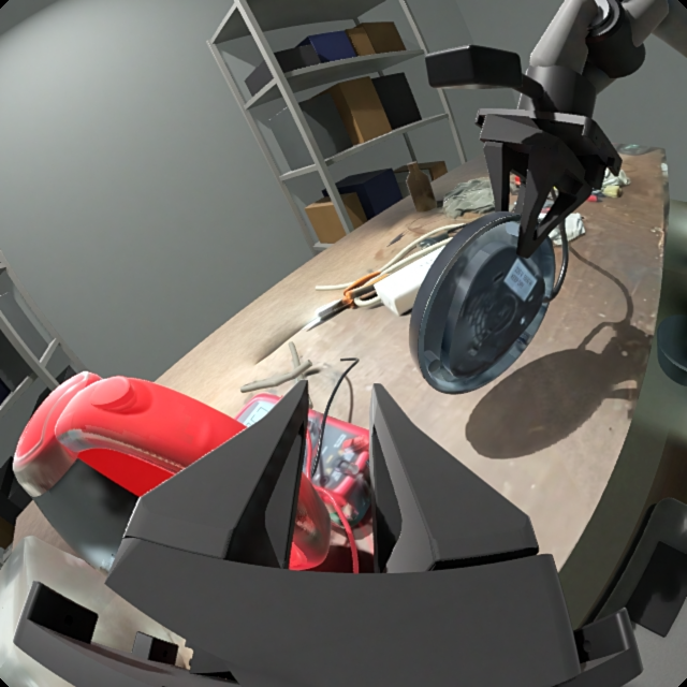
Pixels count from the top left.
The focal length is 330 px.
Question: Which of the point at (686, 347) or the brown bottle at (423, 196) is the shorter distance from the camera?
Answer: the brown bottle at (423, 196)

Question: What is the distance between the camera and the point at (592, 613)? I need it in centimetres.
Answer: about 44.2 centimetres

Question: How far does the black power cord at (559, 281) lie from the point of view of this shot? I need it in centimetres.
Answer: about 26.5 centimetres

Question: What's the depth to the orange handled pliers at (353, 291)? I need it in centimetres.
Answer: about 51.0 centimetres

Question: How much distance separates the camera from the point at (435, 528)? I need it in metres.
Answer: about 0.044 metres

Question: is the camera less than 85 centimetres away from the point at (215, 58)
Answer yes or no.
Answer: no

